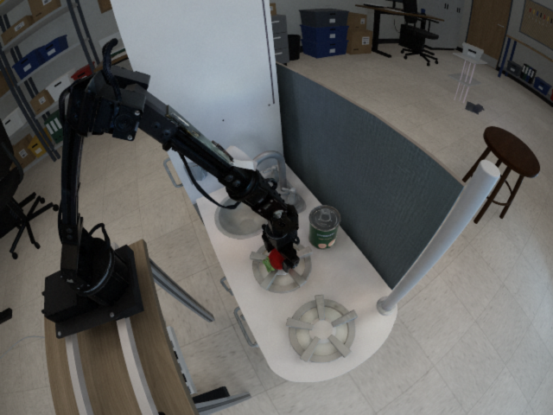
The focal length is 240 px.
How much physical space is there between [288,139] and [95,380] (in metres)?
0.79

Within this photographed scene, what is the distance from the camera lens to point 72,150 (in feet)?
0.58

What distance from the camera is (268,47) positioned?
1.558 feet

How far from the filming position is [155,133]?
0.21 meters

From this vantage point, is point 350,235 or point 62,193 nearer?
point 62,193

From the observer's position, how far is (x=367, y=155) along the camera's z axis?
0.40 m

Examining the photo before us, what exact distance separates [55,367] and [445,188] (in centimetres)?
79.8

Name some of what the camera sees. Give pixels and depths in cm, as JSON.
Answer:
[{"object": "spout", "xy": [282, 180], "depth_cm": 61.6}, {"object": "tin can", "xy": [321, 233], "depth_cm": 50.3}]

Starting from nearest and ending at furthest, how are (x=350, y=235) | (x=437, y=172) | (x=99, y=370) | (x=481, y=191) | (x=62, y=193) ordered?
(x=481, y=191), (x=62, y=193), (x=437, y=172), (x=99, y=370), (x=350, y=235)

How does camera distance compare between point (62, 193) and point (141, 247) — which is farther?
point (141, 247)

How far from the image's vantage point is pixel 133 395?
28.6 centimetres

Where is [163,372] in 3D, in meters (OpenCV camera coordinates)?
(-0.191, 0.279, 0.319)

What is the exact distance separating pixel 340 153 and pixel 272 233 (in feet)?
0.72

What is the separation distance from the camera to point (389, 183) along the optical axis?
37.6 cm

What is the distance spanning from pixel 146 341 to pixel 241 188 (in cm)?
33.2

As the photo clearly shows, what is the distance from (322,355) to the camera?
1.297 feet

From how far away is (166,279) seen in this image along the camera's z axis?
59.6cm

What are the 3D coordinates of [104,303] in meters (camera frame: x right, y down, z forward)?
(-0.291, 0.161, 0.320)
